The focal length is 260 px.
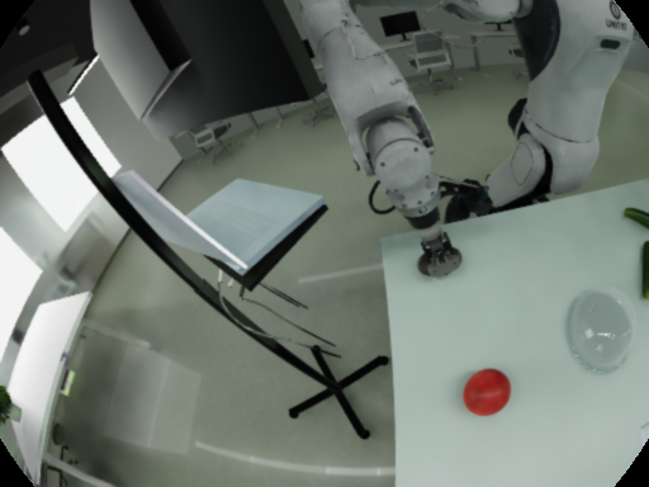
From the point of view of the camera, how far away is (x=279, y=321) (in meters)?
1.482

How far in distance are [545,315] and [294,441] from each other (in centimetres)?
115.2

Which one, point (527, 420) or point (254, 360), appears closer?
point (527, 420)

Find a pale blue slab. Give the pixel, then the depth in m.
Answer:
(224, 220), 0.565 m

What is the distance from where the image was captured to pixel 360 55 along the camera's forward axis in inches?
10.89

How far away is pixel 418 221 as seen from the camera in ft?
1.272

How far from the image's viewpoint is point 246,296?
1.716m

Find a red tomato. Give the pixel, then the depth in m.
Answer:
(484, 392), 0.268 m

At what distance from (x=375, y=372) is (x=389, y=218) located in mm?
1009

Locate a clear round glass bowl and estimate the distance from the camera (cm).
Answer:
(592, 341), 23.4 cm

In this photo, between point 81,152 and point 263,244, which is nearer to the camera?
point 81,152

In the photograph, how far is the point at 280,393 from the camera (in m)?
1.168

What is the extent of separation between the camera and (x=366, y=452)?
0.849 metres

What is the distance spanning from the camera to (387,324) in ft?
4.067

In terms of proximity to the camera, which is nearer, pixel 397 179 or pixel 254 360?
pixel 397 179

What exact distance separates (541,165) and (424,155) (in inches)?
20.53

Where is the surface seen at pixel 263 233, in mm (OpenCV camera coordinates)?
(-116, -18, 481)

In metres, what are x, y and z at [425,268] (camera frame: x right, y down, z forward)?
(0.200, 0.049, 0.491)

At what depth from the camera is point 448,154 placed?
1.976 meters

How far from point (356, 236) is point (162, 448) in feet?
6.397
